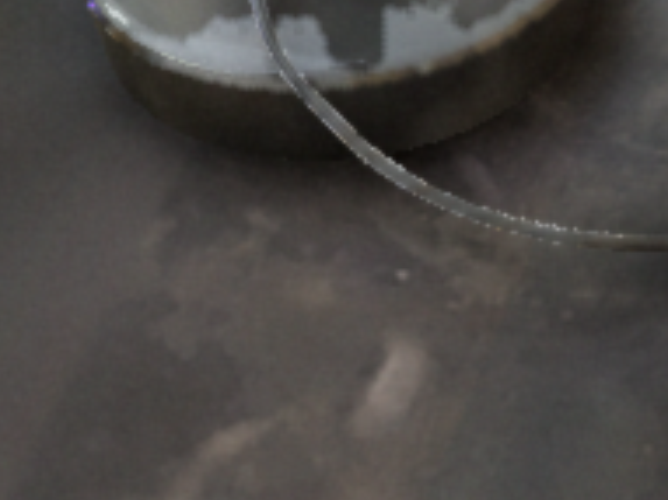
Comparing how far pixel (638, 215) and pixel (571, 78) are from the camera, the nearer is pixel (638, 215).
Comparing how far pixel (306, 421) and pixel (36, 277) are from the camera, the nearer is pixel (306, 421).
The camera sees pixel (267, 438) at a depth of 17.7 cm.
